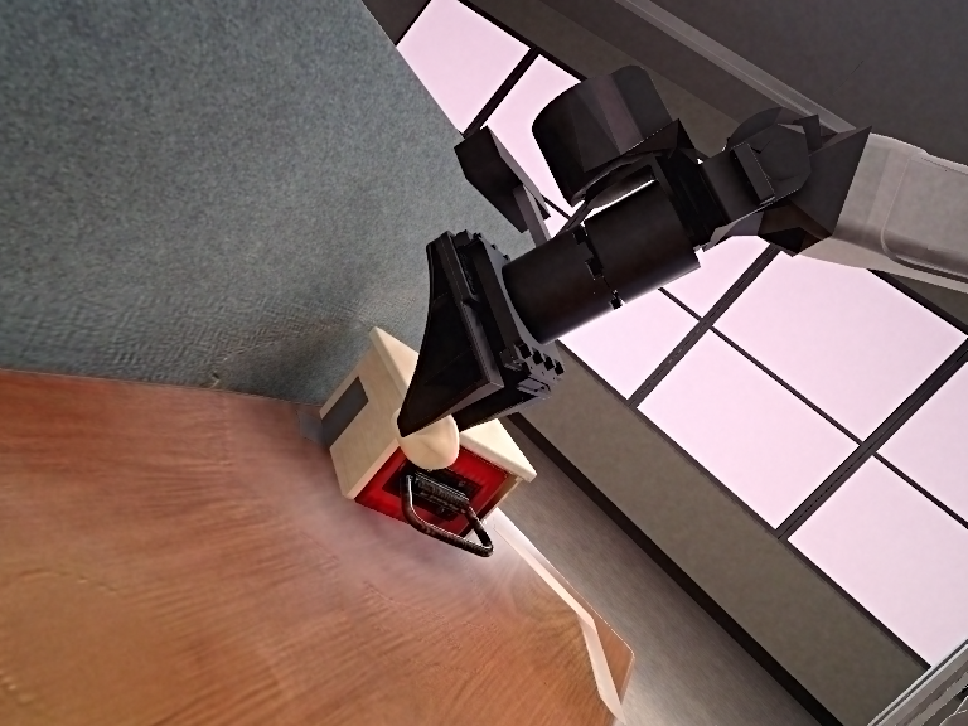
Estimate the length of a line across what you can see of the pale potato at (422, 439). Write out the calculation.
Actual size: about 4.0 cm
Edges: (395, 436), (458, 444)
Size in pixels = sqrt((458 - 395)^2 + (444 - 436)^2) = 64 px
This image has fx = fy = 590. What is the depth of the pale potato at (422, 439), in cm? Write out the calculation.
Distance from the camera = focal length * actual size / size in pixels = 590 * 4.0 / 64 = 36.9 cm
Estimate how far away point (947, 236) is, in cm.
29.3
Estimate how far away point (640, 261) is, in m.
0.32
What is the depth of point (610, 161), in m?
0.32
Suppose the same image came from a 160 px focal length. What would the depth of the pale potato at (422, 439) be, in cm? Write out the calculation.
Distance from the camera = focal length * actual size / size in pixels = 160 * 4.0 / 64 = 10.0 cm
